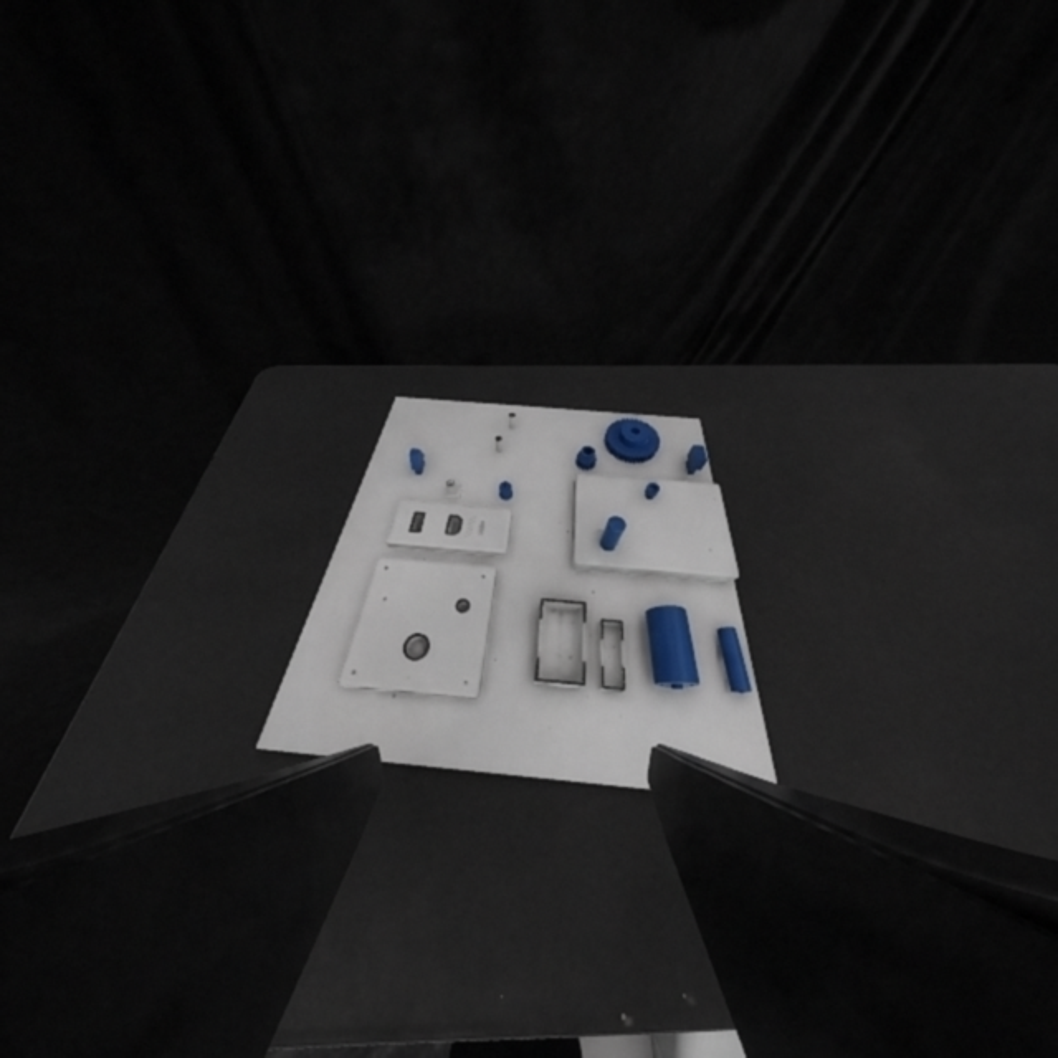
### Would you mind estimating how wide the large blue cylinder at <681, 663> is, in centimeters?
Roughly 3.2 cm.

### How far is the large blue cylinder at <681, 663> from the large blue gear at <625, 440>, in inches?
Looks like 9.5 in.

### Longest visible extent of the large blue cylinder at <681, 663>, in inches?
It comes to about 2.5 in.

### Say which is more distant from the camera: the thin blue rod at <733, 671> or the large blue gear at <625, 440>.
I think the large blue gear.

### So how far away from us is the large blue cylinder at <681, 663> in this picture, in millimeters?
Roughly 267 mm from the viewpoint.

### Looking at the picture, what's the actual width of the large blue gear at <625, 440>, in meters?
I'd put it at 0.061 m.

